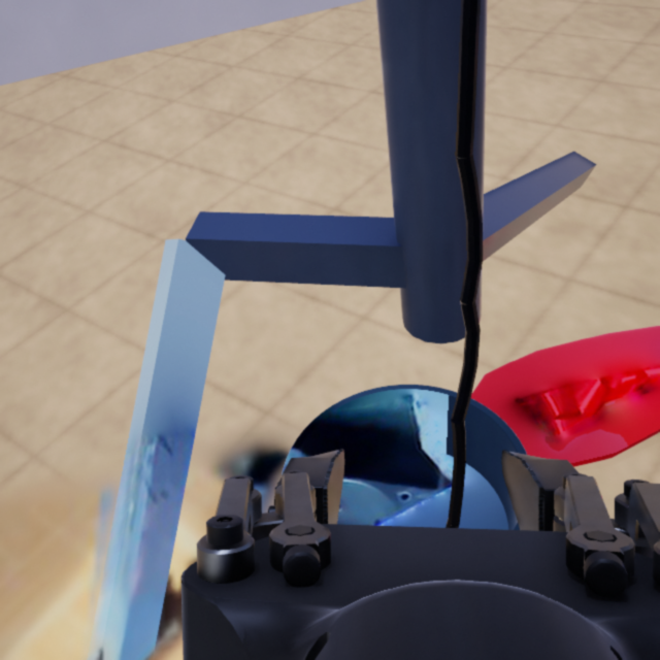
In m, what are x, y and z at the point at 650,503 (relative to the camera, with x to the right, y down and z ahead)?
(0.062, 0.034, 0.136)

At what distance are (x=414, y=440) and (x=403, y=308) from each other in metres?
0.22

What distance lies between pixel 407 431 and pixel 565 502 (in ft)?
2.72

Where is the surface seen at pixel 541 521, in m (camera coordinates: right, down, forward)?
(0.052, 0.047, 0.172)

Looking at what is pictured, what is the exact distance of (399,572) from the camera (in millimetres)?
122

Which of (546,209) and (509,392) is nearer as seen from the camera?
(509,392)

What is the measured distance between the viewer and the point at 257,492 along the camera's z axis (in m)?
0.17

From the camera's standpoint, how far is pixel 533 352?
124.4 centimetres

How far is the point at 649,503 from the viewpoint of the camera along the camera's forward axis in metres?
0.14

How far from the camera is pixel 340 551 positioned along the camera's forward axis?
13.1cm

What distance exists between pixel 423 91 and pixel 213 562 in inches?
23.54

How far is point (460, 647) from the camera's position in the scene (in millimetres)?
76

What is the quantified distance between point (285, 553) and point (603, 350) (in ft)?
3.87

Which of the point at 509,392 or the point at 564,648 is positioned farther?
the point at 509,392

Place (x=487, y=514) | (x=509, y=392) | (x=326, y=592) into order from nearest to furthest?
(x=326, y=592), (x=487, y=514), (x=509, y=392)

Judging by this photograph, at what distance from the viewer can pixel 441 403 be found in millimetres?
930

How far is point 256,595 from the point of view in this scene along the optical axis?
11.3 cm
